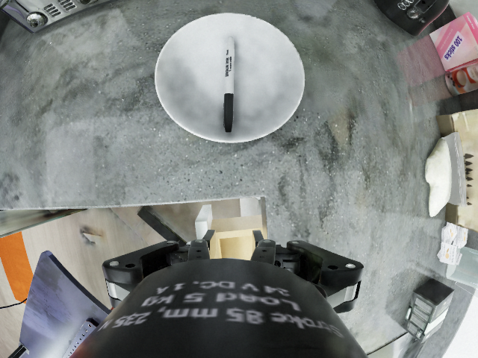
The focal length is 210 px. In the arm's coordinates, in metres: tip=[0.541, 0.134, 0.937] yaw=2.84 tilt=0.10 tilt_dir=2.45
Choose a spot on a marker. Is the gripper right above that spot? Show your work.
Marker: pixel (229, 46)
Spot straight below the gripper: (222, 182)
Gap right in the image ≈ -0.002 m
Gap up in the image ≈ 0.229 m
Image right, in the arm's axes = (cos(yaw), sin(yaw)) = (cos(2.84), sin(2.84)) = (-0.955, 0.297)
Image up, in the arm's axes = (-sin(yaw), cos(yaw)) = (-0.297, -0.955)
Move = gap right × image right + gap up × image up = -0.002 × (-0.955, 0.297) + 0.229 × (-0.297, -0.955) = (-0.066, -0.219) m
Target = tip + move = (0.541, 0.134) + (-0.066, -0.219) = (0.475, -0.085) m
Distance to move = √((-0.066)² + (-0.219)²) = 0.229 m
Lined up (within 0.02 m)? 0.229 ≥ 0.02, so no
